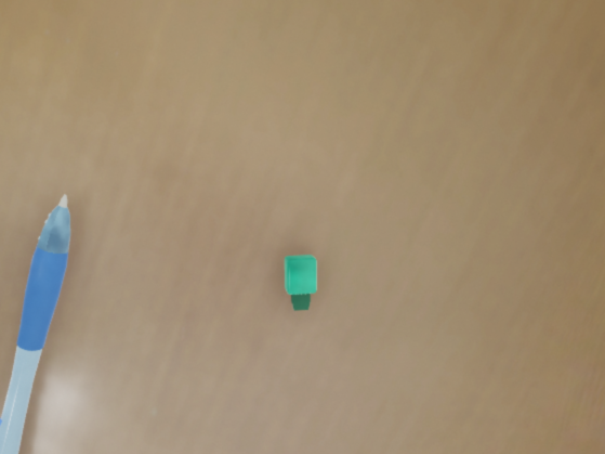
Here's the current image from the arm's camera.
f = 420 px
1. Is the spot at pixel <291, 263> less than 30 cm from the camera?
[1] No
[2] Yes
2
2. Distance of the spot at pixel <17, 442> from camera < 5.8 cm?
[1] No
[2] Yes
1
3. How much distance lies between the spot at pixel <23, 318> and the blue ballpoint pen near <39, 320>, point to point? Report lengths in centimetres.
0.6 cm
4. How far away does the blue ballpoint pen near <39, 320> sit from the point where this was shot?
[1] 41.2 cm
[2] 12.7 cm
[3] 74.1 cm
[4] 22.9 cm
2
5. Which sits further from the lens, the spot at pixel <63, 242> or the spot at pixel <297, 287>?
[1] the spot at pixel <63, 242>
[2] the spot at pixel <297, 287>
2
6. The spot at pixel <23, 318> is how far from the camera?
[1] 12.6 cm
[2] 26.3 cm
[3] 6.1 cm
1
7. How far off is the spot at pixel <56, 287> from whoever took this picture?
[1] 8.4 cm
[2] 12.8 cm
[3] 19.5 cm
2
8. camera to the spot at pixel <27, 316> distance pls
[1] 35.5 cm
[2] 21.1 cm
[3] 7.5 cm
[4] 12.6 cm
4
